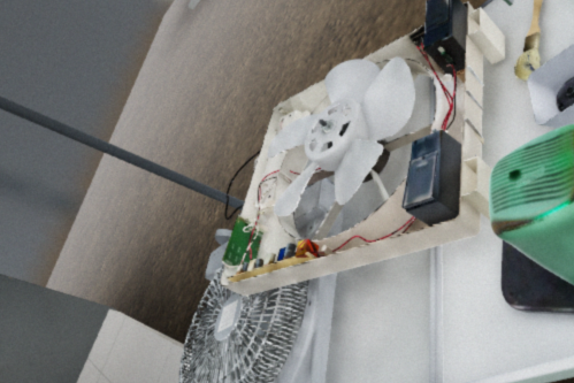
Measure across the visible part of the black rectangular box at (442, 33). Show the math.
Actual size ≈ 6.0 cm
Edge pixels: (424, 33), (466, 35)
Size in pixels = √((466 − 424)² + (35 − 33)²) = 42 px
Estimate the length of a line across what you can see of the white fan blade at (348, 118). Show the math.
Actual size ≈ 28.1 cm
Edge pixels: (277, 214), (395, 57)
Size in pixels = √((395 − 277)² + (214 − 57)²) = 196 px
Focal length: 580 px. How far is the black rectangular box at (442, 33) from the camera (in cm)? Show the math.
Depth = focal length × actual size ÷ size in pixels = 580 × 6.0 ÷ 42 = 82.9 cm
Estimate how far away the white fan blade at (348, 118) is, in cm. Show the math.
Depth = focal length × actual size ÷ size in pixels = 580 × 28.1 ÷ 196 = 83.2 cm
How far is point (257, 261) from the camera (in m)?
0.86
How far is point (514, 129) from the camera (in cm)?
75.9
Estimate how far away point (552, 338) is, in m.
0.58
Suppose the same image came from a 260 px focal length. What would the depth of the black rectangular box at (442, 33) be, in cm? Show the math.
Depth = focal length × actual size ÷ size in pixels = 260 × 6.0 ÷ 42 = 37.1 cm
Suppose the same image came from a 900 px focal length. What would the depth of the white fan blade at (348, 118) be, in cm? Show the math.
Depth = focal length × actual size ÷ size in pixels = 900 × 28.1 ÷ 196 = 129.0 cm
